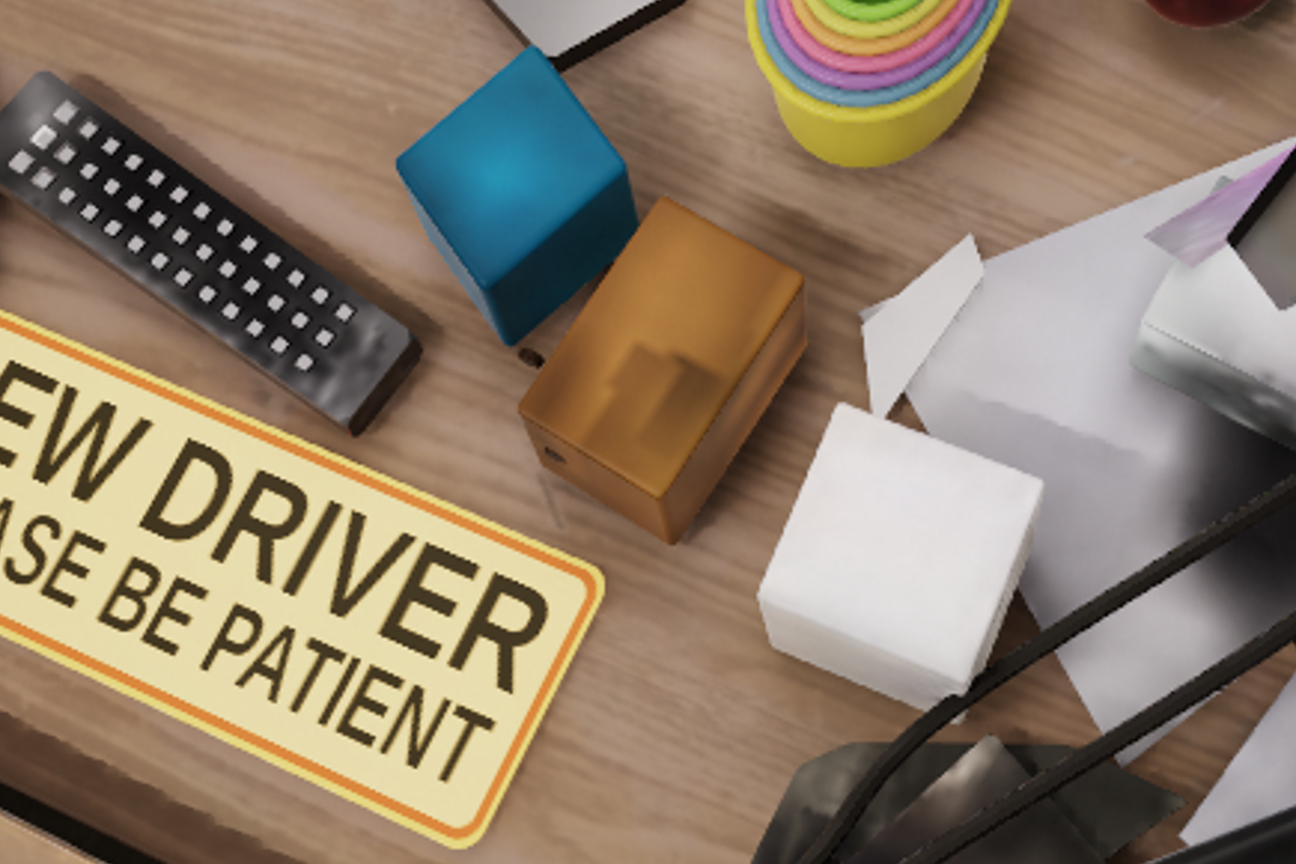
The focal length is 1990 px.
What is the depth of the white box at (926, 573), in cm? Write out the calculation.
Physical size ~ 6.7 cm
Endpoints: (789, 518), (1006, 605)
Size in the image = sqrt((1006 - 789)**2 + (605 - 518)**2) = 234 px
Depth = focal length * physical size / size in the image = 1990 * 6.7 / 234 = 57.0 cm
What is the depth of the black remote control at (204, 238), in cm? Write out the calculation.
Physical size ~ 4.3 cm
Endpoints: (158, 303), (231, 202)
Size in the image = sqrt((231 - 158)**2 + (303 - 202)**2) = 125 px
Depth = focal length * physical size / size in the image = 1990 * 4.3 / 125 = 68.5 cm
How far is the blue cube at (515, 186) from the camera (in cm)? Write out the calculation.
Physical size ~ 7.3 cm
Endpoints: (456, 109), (587, 282)
Size in the image = sqrt((587 - 456)**2 + (282 - 109)**2) = 217 px
Depth = focal length * physical size / size in the image = 1990 * 7.3 / 217 = 66.9 cm
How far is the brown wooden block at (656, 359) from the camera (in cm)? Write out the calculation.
Physical size ~ 9.5 cm
Endpoints: (574, 485), (735, 238)
Size in the image = sqrt((735 - 574)**2 + (485 - 238)**2) = 295 px
Depth = focal length * physical size / size in the image = 1990 * 9.5 / 295 = 64.1 cm
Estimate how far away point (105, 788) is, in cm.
64.6
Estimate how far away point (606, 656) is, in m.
0.643
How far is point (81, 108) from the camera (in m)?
0.703
